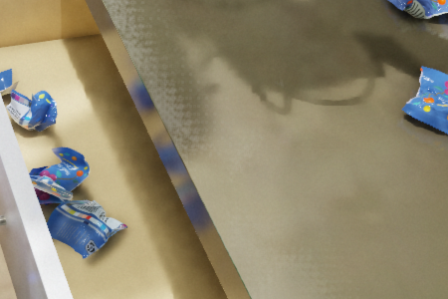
Quick check: width of the blue sachet at (89,236)?
Answer:
6.0 cm or so.
